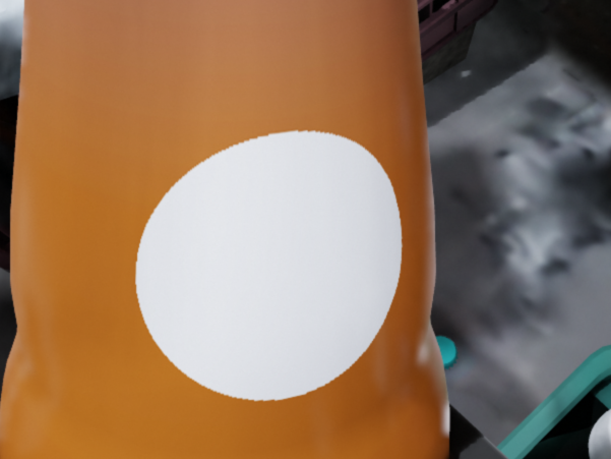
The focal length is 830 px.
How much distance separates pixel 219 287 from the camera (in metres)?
0.062

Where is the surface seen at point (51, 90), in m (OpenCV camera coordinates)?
(-0.019, -0.010, 0.060)

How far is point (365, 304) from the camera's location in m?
0.067

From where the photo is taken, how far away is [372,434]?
0.248 ft

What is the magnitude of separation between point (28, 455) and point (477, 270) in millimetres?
527

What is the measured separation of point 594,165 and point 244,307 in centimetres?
60.8

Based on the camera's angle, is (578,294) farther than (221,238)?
Yes

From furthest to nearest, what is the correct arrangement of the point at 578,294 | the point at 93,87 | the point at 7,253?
the point at 578,294 > the point at 7,253 > the point at 93,87

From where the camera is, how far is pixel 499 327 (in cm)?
56.5

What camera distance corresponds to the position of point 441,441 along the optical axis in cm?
8.7

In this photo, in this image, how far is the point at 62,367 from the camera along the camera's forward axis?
0.229ft

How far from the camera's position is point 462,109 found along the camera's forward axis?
647mm

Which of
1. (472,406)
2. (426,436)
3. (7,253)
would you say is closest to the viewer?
(426,436)

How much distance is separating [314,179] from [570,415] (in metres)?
0.282

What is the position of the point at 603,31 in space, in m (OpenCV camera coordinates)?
(0.246, -0.164, 0.687)

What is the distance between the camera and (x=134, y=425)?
0.227ft

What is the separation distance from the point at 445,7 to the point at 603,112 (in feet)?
0.561

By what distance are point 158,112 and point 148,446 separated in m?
0.030

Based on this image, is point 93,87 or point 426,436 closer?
point 93,87

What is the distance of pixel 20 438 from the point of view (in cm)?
8.0

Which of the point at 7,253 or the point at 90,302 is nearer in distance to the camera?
the point at 90,302

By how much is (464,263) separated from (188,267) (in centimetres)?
54.0

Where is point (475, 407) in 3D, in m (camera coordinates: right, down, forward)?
(0.109, 0.114, 0.540)
